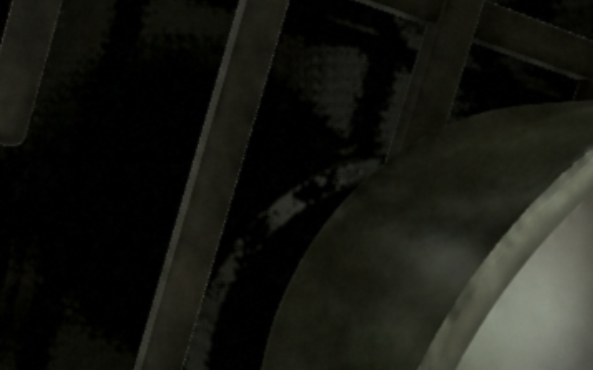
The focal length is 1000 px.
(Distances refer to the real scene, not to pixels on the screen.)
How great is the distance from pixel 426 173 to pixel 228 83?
6.1cm

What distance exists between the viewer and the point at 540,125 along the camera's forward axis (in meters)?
0.180

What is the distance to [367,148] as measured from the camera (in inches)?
12.60

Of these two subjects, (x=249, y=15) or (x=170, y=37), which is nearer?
(x=249, y=15)

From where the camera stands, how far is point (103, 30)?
0.280 metres

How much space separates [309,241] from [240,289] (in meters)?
0.027

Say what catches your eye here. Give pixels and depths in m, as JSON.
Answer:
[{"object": "stove grate", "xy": [470, 22], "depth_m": 0.252}]

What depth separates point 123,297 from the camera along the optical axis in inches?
11.59

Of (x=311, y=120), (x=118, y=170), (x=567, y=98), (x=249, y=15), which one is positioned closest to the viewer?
(x=249, y=15)

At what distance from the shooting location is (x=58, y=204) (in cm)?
28.2

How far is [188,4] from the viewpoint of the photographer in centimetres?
28.9

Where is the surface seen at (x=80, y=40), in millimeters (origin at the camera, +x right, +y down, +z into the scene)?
(-60, -40, 278)

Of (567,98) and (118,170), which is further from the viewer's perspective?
(567,98)

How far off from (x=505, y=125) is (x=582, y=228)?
5.6 cm

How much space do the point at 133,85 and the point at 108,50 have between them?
0.012 meters

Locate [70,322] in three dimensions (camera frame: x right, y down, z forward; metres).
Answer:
(-0.066, 0.040, 0.289)

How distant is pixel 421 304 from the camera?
0.506ft

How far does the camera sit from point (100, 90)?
0.282 meters
